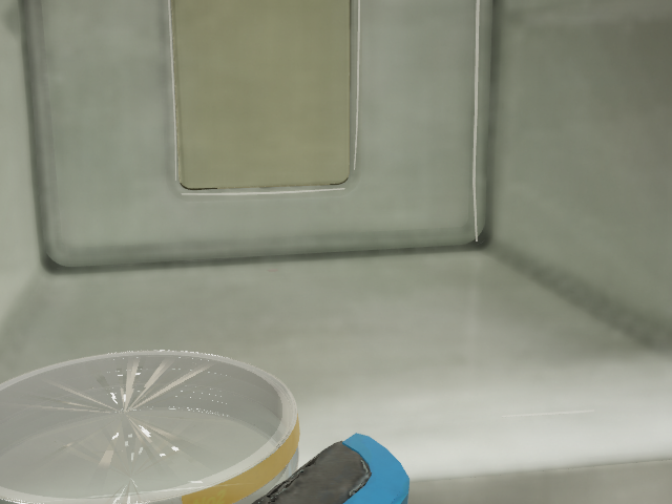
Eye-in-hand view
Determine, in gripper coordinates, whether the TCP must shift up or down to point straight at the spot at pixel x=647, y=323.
down
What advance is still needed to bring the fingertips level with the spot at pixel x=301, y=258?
298 millimetres
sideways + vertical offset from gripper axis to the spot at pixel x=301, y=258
right 27 millimetres and down 21 millimetres
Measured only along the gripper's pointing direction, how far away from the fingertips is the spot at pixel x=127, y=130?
281 millimetres
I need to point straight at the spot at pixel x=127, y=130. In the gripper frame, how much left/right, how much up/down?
left 69 millimetres and up 54 millimetres
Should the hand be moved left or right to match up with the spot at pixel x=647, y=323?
right
